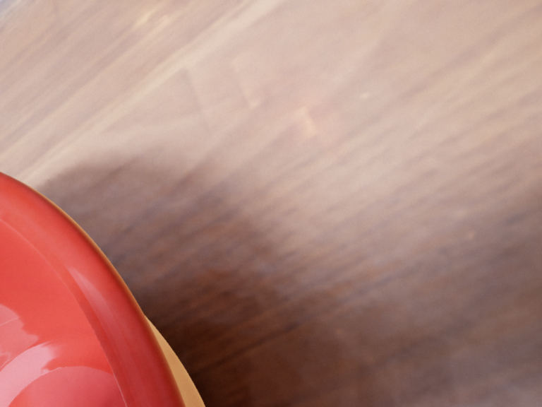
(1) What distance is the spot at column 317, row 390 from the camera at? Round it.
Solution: 11 cm
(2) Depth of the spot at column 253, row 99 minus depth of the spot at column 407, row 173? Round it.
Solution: 2 cm
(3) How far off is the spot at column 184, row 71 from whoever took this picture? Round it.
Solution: 15 cm
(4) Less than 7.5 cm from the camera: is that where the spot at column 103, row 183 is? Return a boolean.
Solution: false
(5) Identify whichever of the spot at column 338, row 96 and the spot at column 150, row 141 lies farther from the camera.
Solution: the spot at column 150, row 141
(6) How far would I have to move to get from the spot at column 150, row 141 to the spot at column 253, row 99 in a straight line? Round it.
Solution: 3 cm
